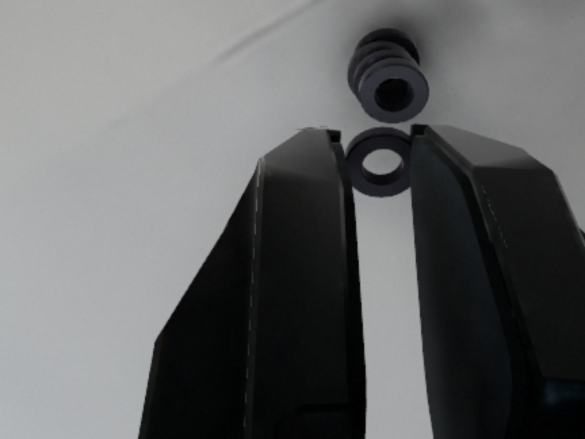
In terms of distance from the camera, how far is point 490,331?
67 millimetres

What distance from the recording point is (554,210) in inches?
2.89

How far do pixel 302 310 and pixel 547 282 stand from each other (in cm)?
1.8

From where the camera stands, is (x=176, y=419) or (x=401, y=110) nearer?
(x=176, y=419)

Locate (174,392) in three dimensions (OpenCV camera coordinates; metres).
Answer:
(-0.009, 0.013, 0.067)

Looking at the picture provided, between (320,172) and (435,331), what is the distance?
2.1 cm

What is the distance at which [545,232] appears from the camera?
0.071m

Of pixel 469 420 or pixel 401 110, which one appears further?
pixel 401 110

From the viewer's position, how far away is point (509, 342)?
0.062 m

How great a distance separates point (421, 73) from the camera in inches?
4.69

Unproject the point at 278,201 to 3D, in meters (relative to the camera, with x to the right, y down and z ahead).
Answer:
(-0.001, -0.002, 0.075)

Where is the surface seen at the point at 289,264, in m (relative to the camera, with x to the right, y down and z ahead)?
(0.000, 0.004, 0.069)

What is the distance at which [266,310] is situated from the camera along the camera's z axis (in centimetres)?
6.5

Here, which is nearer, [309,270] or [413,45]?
[309,270]

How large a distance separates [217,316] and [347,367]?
1.6 cm

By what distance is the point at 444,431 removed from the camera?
0.275 feet

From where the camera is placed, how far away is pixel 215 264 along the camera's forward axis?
0.079m

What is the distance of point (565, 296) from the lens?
65 mm
